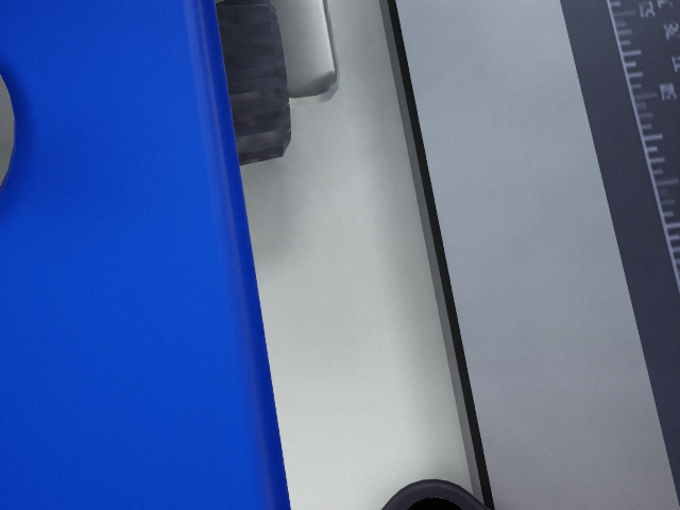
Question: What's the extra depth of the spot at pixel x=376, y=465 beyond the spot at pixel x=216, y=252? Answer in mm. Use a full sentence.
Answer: The depth gap between the spot at pixel x=216, y=252 and the farther spot at pixel x=376, y=465 is 231 millimetres.

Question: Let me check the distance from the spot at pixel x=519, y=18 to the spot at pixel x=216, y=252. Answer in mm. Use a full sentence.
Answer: From the spot at pixel x=519, y=18 to the spot at pixel x=216, y=252 it is 292 millimetres.

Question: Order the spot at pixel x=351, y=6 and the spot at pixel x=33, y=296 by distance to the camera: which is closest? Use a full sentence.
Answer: In this photo, of the spot at pixel x=351, y=6 and the spot at pixel x=33, y=296, the one closer to the camera is the spot at pixel x=33, y=296.

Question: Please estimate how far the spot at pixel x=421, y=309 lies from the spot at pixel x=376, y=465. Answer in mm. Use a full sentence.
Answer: A straight line from the spot at pixel x=421, y=309 to the spot at pixel x=376, y=465 would be 42 millimetres long.

